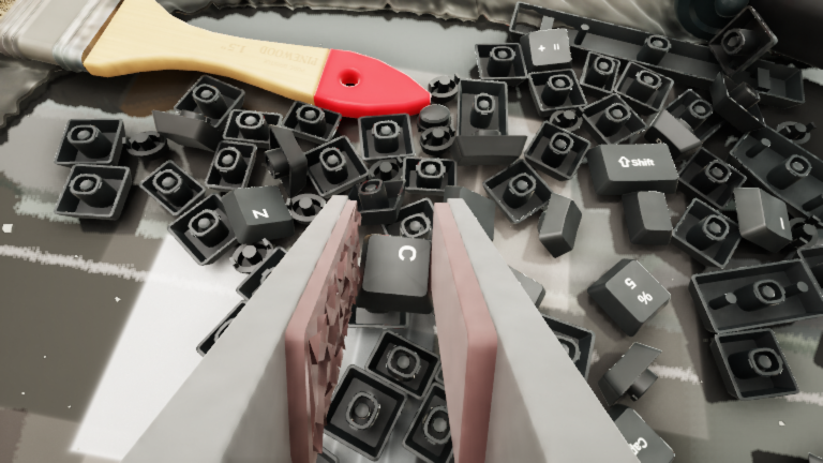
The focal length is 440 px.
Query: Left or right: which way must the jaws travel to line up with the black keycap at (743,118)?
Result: right
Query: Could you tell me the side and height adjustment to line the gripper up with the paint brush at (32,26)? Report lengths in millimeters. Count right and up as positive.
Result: [-125, +52]
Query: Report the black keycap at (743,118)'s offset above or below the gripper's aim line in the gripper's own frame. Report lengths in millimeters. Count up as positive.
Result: +23
